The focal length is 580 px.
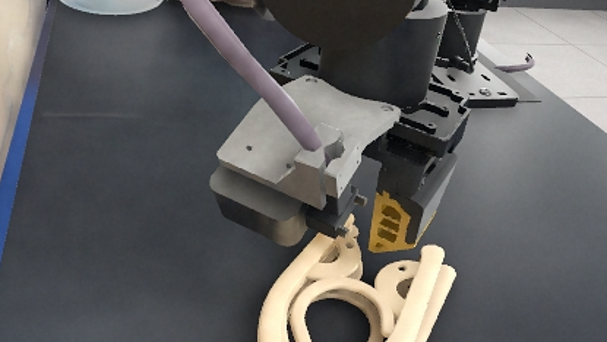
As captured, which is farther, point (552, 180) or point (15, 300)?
point (552, 180)

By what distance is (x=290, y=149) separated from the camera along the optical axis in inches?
9.54

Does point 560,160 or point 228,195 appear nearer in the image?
point 228,195

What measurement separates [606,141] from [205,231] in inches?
14.86

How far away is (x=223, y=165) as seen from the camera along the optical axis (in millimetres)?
251

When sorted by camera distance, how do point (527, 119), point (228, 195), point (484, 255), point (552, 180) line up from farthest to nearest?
1. point (527, 119)
2. point (552, 180)
3. point (484, 255)
4. point (228, 195)

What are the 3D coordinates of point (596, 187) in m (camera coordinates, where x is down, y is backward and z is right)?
(0.013, -0.449, 0.230)

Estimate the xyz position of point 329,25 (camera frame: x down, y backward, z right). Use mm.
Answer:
(-47, -185, 9)

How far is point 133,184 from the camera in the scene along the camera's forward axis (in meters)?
0.385

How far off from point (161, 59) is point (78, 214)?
0.770 ft

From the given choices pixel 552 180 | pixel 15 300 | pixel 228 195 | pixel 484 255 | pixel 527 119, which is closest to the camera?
pixel 228 195

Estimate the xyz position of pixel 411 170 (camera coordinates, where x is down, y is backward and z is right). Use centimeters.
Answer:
(-0.1, -26.8, 5.0)

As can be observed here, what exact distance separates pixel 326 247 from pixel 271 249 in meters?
0.039

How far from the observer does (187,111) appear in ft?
1.552

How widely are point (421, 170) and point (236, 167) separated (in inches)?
3.41

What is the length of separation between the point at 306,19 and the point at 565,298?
9.90 inches

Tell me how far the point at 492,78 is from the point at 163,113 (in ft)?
1.079

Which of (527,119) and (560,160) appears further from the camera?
(527,119)

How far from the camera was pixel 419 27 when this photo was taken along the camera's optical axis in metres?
0.253

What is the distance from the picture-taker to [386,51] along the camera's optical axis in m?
0.257

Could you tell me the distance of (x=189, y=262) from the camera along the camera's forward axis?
333 millimetres

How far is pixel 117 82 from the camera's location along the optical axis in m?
0.500

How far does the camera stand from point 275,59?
58.2cm
